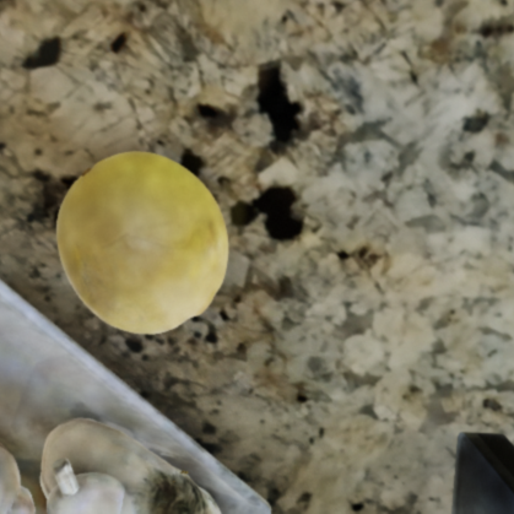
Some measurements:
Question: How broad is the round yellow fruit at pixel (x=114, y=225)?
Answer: 54 mm

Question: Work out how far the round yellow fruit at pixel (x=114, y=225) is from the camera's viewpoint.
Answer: 166 mm

